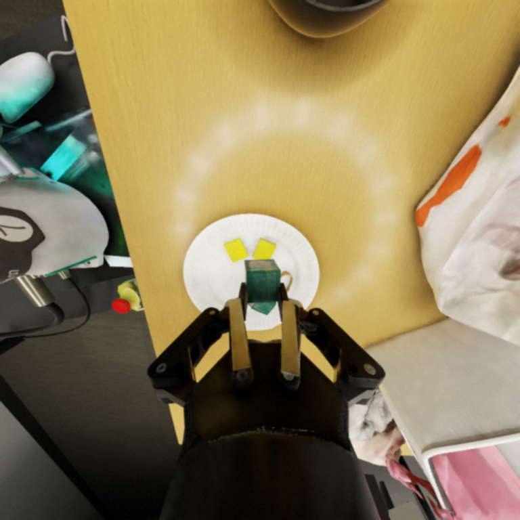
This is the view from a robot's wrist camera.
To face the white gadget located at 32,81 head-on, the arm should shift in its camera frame up.
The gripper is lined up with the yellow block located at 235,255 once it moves 4.2 cm left and 0.7 cm up.
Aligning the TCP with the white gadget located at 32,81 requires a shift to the left.
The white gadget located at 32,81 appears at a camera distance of 21.5 cm.
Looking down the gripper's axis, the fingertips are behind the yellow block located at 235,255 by 8.2 cm.
